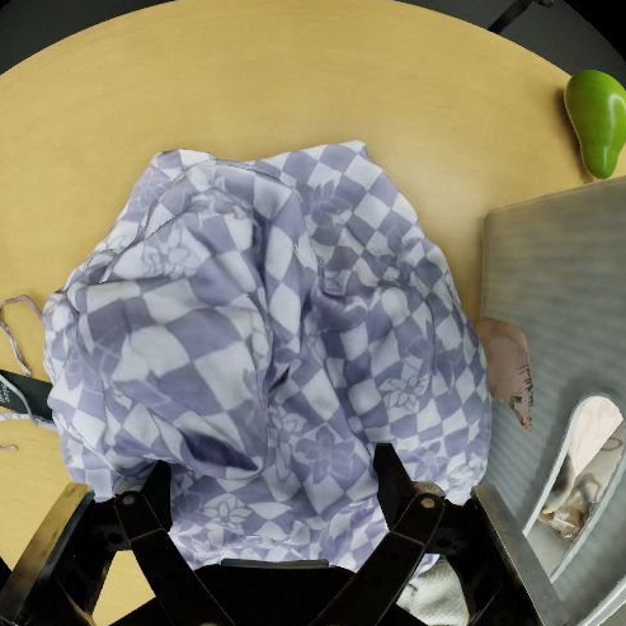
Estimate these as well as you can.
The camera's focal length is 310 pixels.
The point at x=56, y=90 is more remote from the camera than the point at x=100, y=532 by 6.6 cm.
Of the pair the point at x=365, y=117 and the point at x=408, y=349, the one farther out is the point at x=365, y=117.
Relative to the camera, the point at x=490, y=160 sits at a depth of 17.0 cm.
Seen from the camera, the point at x=45, y=255 lies at a depth of 15.1 cm.
